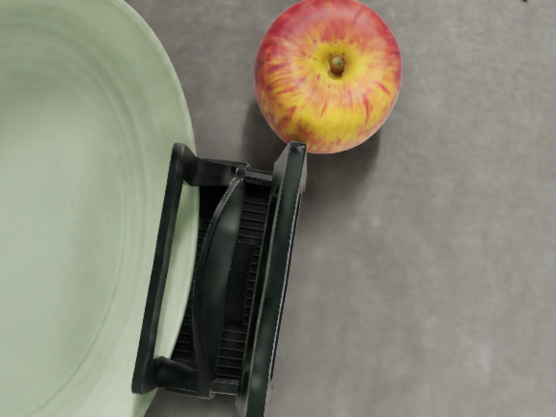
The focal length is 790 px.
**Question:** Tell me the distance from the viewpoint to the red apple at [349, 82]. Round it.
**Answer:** approx. 35 cm

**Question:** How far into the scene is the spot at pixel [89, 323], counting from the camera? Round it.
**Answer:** approx. 35 cm

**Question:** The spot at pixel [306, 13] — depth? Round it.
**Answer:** approx. 35 cm

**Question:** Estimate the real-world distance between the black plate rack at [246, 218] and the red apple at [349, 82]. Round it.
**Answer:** approx. 9 cm

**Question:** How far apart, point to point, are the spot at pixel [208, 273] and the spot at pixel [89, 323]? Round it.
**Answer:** approx. 6 cm

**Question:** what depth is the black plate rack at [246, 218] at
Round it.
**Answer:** approx. 39 cm

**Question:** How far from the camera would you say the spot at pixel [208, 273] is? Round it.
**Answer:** approx. 37 cm

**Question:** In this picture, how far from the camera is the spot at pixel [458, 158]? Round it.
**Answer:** approx. 40 cm

